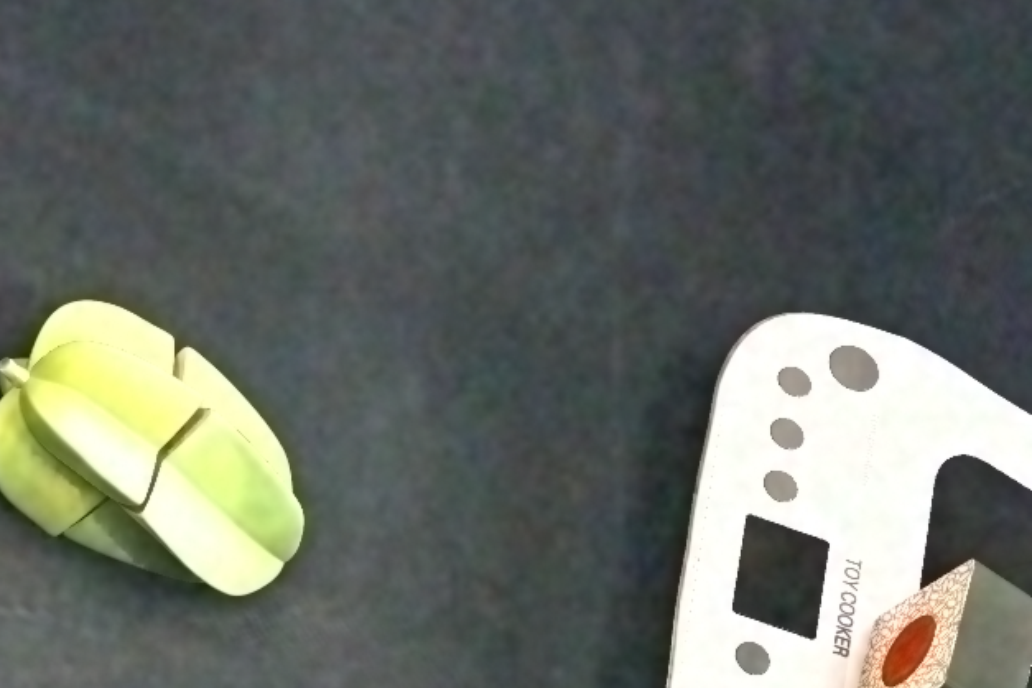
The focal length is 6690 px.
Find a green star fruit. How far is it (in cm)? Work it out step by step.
Location: (120, 381)
Edge pixels: (22, 513), (139, 317)
Span in the image = sqrt((139 - 22)**2 + (513 - 317)**2) = 228 px
Real span ~ 4.8 cm
Distance = focal length * real span / span in the image = 6690 * 4.8 / 228 = 140.8 cm
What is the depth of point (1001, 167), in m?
1.643
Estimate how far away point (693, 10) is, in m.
1.595
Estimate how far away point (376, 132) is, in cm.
151.5
